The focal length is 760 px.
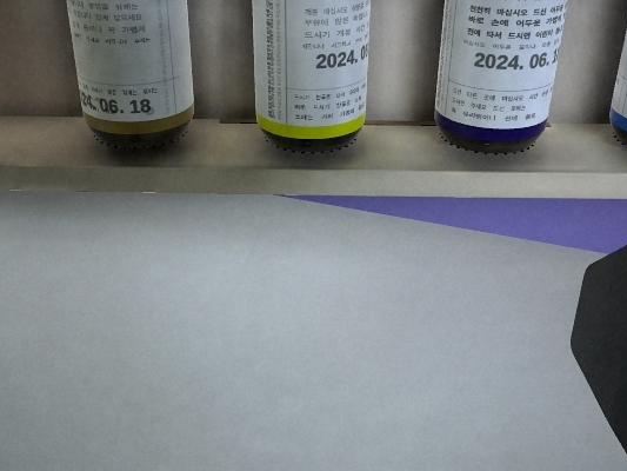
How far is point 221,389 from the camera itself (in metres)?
0.226

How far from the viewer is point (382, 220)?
0.649 feet

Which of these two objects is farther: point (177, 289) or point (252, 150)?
point (177, 289)

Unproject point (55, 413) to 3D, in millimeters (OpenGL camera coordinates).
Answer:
(-79, -55, -232)

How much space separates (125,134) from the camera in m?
0.158

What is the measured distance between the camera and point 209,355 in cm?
22.0

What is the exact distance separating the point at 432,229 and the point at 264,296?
50 mm

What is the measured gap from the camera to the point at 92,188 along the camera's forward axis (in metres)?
0.163

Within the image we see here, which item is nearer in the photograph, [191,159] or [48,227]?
[191,159]

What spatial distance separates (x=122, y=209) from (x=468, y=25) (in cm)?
9.9

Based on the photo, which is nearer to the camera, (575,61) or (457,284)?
(575,61)

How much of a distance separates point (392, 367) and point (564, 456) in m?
0.066

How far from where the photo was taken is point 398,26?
0.558 ft

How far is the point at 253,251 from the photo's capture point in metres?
0.203

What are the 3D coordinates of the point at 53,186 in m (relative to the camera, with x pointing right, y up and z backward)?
(-0.056, 0.011, -0.162)

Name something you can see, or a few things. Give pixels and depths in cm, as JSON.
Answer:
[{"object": "white bottle", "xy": [321, 53], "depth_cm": 14.9}]

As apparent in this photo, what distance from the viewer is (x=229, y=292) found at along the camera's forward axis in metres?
0.209

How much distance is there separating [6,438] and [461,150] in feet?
0.553
